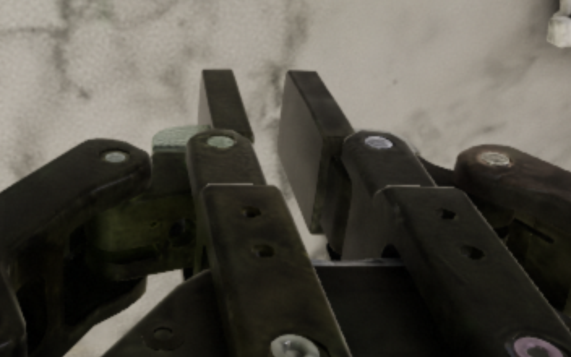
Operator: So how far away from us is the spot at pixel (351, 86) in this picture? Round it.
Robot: About 28 cm
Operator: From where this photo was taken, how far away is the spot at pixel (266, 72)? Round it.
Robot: About 27 cm
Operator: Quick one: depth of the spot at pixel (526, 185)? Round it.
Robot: About 13 cm
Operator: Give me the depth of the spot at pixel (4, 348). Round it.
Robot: About 8 cm
